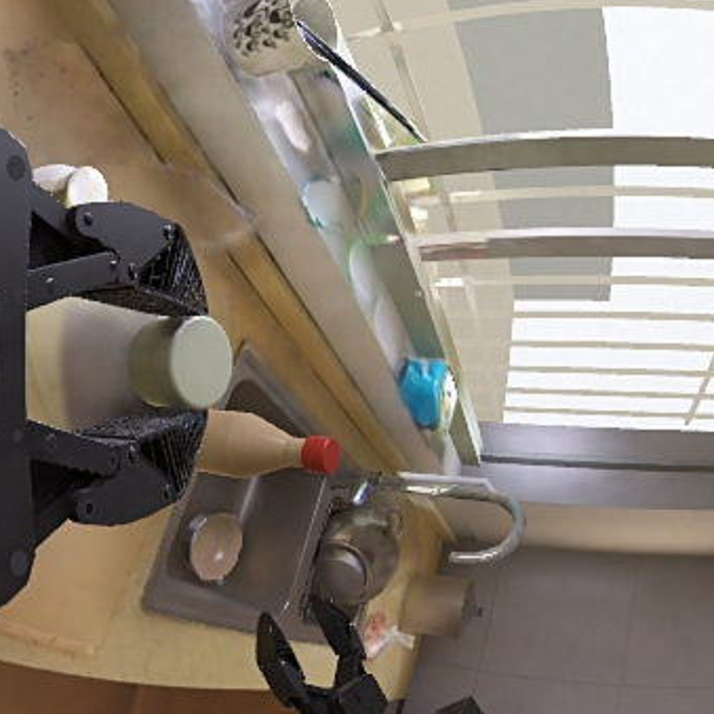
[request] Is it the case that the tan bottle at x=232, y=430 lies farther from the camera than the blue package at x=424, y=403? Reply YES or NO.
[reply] NO.
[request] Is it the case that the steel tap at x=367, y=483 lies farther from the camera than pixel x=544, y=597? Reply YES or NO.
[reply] NO.
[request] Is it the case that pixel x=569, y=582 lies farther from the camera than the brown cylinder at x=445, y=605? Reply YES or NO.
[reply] YES.
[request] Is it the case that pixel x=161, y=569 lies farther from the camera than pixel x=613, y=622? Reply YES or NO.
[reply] NO.
